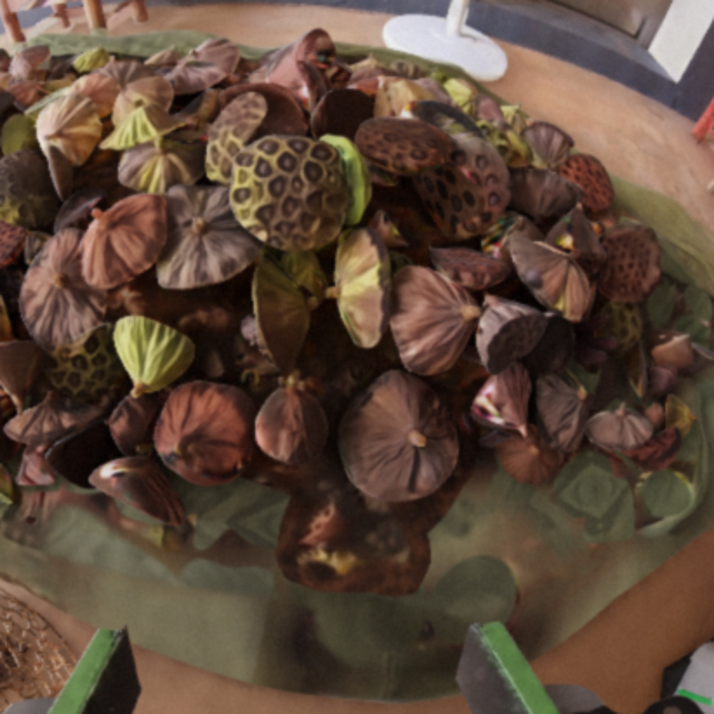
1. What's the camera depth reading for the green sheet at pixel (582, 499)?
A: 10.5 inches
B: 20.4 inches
B: 20.4 inches
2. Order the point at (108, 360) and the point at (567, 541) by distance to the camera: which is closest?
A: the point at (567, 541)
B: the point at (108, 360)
B: the point at (108, 360)
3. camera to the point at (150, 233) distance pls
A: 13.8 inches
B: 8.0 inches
A: 13.8 inches
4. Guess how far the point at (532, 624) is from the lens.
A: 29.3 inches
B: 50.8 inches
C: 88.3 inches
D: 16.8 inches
D: 16.8 inches
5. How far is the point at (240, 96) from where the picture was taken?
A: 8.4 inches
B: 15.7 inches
B: 15.7 inches
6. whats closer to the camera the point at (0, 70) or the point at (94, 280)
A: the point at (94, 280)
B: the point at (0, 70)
A: the point at (94, 280)
